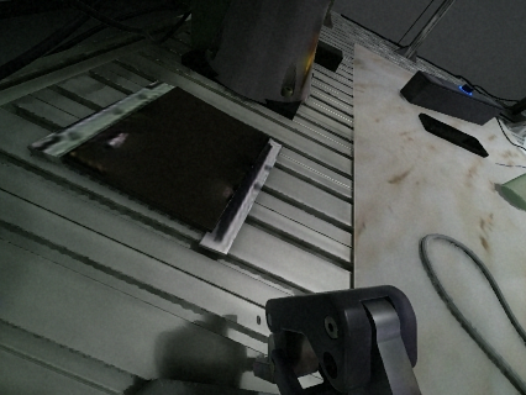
Tell me if the dark square panel seen at (235, 159) would slide into a 0.097 meters opening without touching the sides.
A) Yes
B) No
-> B
whats closer to the camera the black smartphone seen at (452, 136) or the dark square panel seen at (235, 159)
A) the dark square panel
B) the black smartphone
-> A
Order the dark cable seen at (136, 31) and the dark grey speaker seen at (442, 99) by distance to the camera: which is closest?
A) the dark cable
B) the dark grey speaker
-> A
